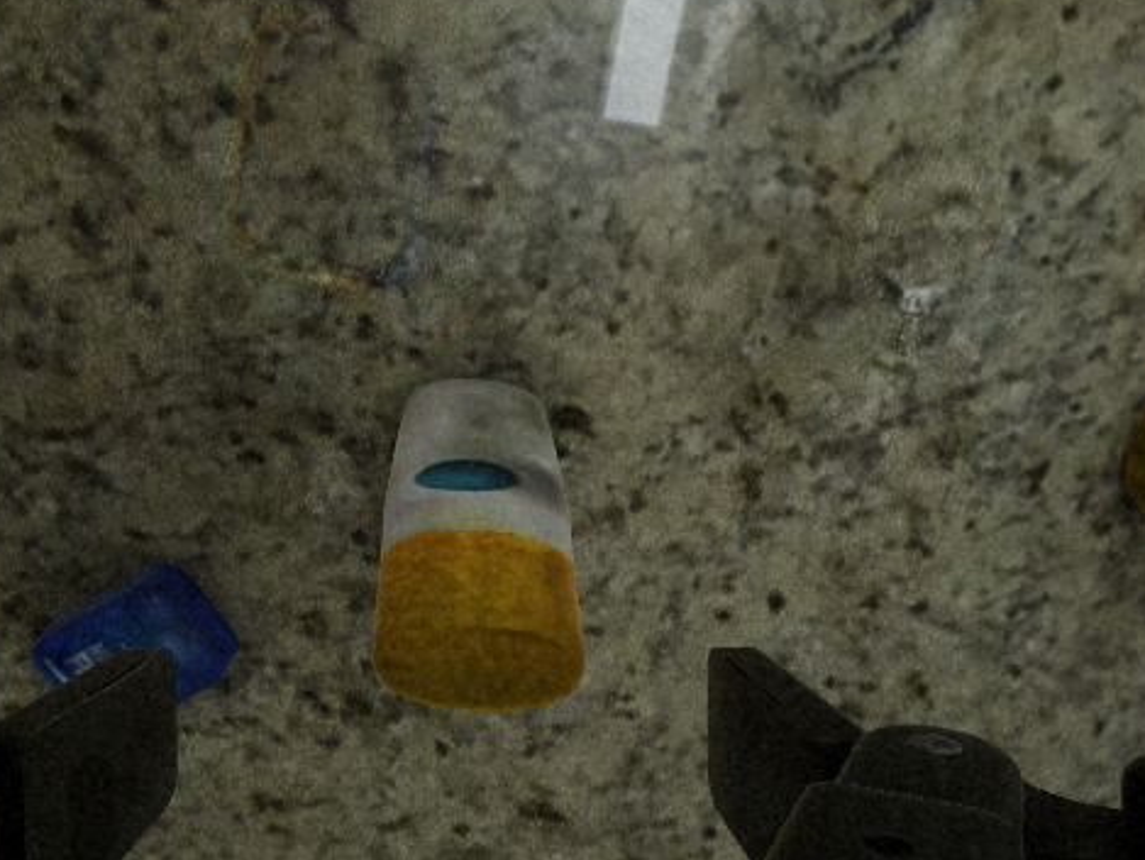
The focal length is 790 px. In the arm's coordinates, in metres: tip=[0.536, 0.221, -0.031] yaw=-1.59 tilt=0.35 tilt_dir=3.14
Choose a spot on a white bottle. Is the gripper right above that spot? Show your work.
White bottle: pixel (433, 484)
Going straight down, the gripper lands at: (442, 677)
Offset right in the picture ≈ -0.003 m
Offset up in the picture ≈ 0.014 m
Picture right, in the arm's axes = (cos(yaw), sin(yaw)) = (cos(-1.59), sin(-1.59)) = (-0.019, -1.000)
Picture up, in the arm's axes = (-sin(yaw), cos(yaw)) = (1.000, -0.019)
Move = offset right * picture right + offset up * picture up = -0.003 * (-0.019, -1.000) + 0.014 * (1.000, -0.019) = (0.014, 0.003) m
Goal = tip + move = (0.536, 0.221) + (0.014, 0.003) = (0.550, 0.224) m
Length of the move = sqrt(0.014^2 + 0.003^2) = 0.014 m
Lined up (within 0.02 m)? 0.014 < 0.02, so yes
